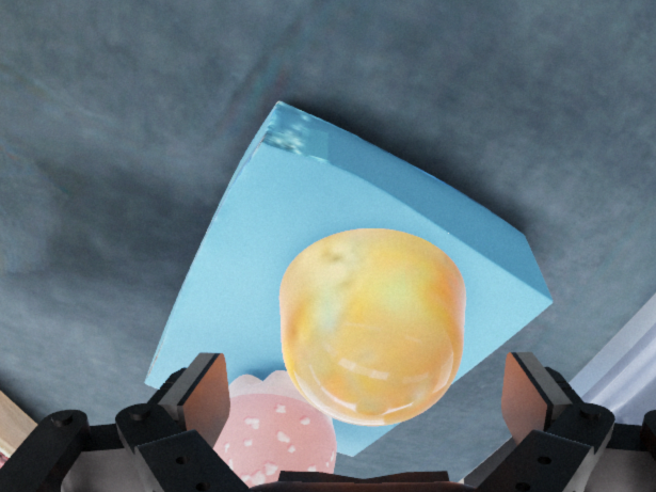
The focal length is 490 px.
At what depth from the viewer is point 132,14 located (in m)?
0.179

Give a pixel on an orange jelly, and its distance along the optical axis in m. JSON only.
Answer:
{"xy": [394, 366], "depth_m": 0.153}

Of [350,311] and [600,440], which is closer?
[600,440]

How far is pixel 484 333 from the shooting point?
0.208 meters

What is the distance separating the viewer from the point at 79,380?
35.0cm

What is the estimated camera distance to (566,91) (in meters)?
0.186

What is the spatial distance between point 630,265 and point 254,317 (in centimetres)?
20.3

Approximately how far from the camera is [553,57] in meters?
0.177

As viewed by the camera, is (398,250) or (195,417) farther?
(398,250)

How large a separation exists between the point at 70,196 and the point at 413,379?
0.198 metres

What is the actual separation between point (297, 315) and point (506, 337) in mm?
100

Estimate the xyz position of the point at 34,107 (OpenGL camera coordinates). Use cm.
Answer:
(-14.3, 7.0, -20.6)

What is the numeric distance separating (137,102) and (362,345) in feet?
0.477

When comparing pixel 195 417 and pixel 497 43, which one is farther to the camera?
pixel 497 43

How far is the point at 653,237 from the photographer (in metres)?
0.226

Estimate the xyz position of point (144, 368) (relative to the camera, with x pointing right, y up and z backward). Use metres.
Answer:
(-0.132, -0.085, -0.330)

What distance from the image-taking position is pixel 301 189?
0.169 m

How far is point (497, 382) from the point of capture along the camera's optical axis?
31.2 centimetres
